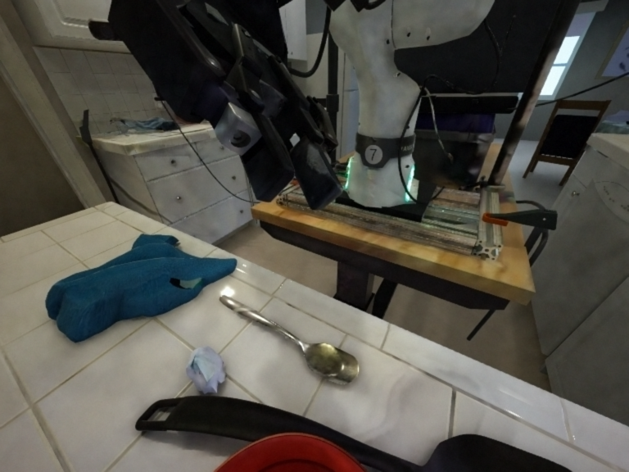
Input: What's the range from the camera to the drawer near (169, 158) (mm)? Reply in plain English.
Output: The distance from the camera to the drawer near (169, 158) is 1410 millimeters.
Input: distance the blue towel near (115, 292) and the metal spoon near (335, 367)
(in mm) Reply in plain English.
Output: A string stretched from the blue towel near (115, 292) to the metal spoon near (335, 367) would measure 271 millimeters.
Input: Less than 560 millimeters between the lens and the blue towel near (115, 292)?
Output: yes
Input: Pixel (285, 74) or the metal spoon near (335, 367): which one is farther away from the camera? Reply in plain English.
Output: Between pixel (285, 74) and the metal spoon near (335, 367), the one lying at greater depth is the metal spoon near (335, 367).
Input: What's the camera depth reading for pixel (557, 264) (mm)? Reply in plain English.
Output: Pixel (557, 264) lies at roughly 1157 millimeters from the camera.
Input: camera to pixel (432, 225) longer than camera to pixel (450, 13)?
Output: yes
Input: How far do you reckon the drawer near (169, 158) is from pixel (167, 132) (mm)? Reply in plain English.
Output: The drawer near (169, 158) and pixel (167, 132) are 253 millimeters apart.
